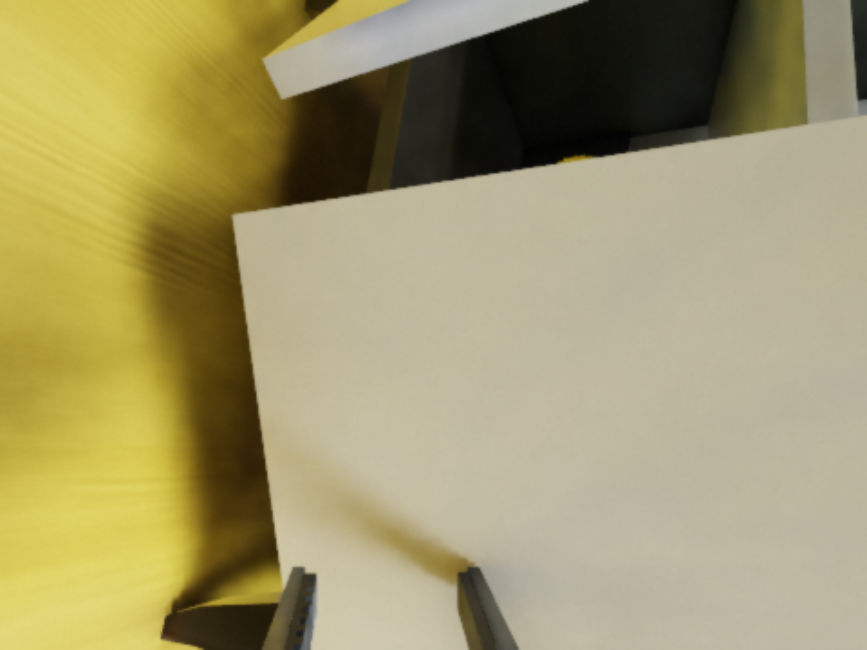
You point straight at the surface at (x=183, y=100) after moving 4.8 inches left and 8.3 inches up.
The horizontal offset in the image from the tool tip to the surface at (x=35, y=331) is 6.5 inches left.
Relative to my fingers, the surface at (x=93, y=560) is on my left.
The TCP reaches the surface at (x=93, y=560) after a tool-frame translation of 6.0 inches left, 2.1 inches down and 4.1 inches forward.
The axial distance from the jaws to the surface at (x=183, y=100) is 6.0 inches.
